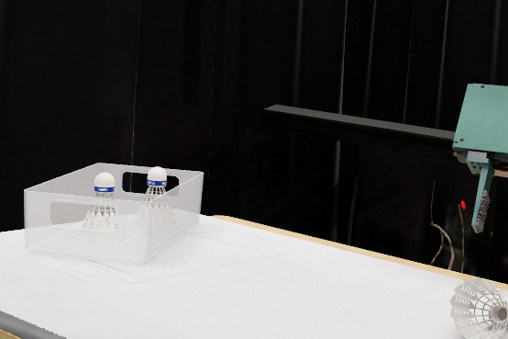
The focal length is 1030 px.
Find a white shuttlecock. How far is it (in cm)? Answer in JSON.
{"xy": [501, 319], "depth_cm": 103.3}
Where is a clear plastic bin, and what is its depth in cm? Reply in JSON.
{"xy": [151, 222], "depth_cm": 120.9}
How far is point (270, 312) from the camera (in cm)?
103.9
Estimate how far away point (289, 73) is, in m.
2.705
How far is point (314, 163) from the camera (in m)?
2.650
